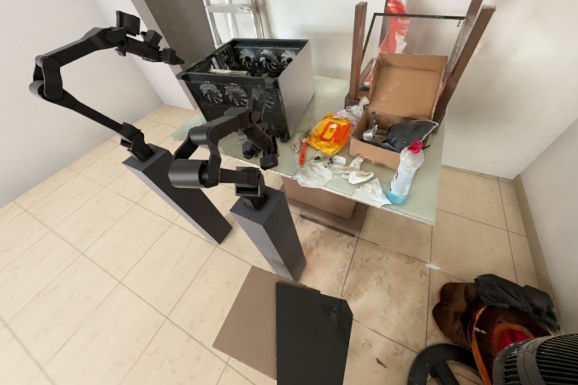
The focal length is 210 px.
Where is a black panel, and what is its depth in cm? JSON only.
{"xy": [311, 323], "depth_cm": 79.2}
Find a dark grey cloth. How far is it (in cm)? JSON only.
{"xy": [490, 290], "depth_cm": 106.7}
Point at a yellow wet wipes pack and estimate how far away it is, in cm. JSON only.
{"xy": [335, 129], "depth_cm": 90.7}
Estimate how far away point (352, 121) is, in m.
0.969
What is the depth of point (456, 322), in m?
1.058
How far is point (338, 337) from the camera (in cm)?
75.9
